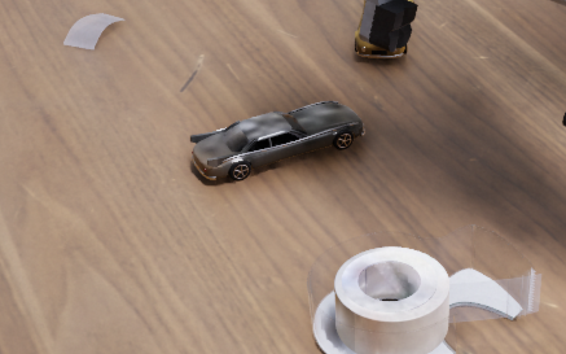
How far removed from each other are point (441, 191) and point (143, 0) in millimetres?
247

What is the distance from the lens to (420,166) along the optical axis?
1.758ft

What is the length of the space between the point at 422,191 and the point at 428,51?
12.4cm

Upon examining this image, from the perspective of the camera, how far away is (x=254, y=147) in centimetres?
53.2

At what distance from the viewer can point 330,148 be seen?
55.2cm

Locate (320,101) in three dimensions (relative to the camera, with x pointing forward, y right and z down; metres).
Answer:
(0.586, 0.018, -0.037)

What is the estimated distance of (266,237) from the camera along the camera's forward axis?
500 mm

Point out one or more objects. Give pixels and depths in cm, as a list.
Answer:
- dark silver toy car (281, 139): 53.6 cm

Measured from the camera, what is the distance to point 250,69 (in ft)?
2.02

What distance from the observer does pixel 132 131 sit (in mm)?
573

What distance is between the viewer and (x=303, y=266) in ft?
1.58

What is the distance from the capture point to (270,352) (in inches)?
17.45

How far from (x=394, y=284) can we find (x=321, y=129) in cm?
11.0

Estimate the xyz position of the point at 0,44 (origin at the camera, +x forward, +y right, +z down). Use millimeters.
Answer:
(651, -152, -71)
